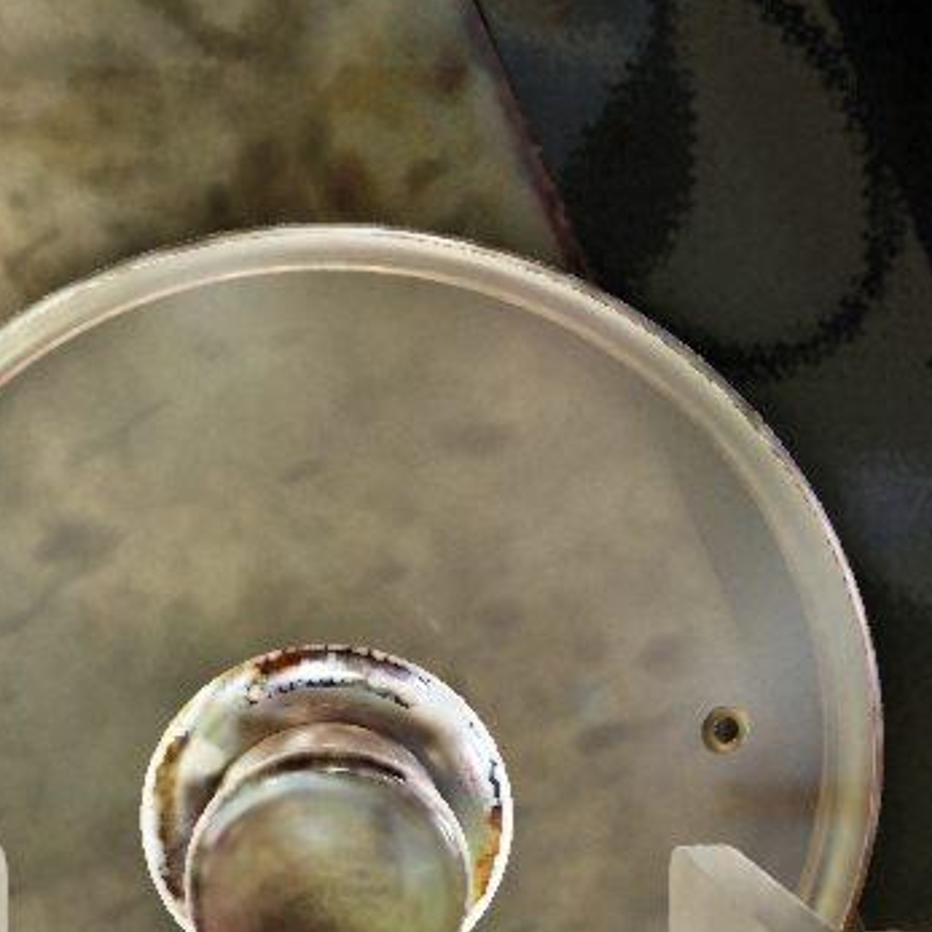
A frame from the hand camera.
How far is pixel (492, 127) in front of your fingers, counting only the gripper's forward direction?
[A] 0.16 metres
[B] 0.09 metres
B
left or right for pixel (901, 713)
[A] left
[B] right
B
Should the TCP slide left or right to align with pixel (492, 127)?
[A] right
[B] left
A
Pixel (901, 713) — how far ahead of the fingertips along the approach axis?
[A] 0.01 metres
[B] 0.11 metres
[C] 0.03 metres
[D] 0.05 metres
B
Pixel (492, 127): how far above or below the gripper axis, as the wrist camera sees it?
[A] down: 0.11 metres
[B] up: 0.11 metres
B
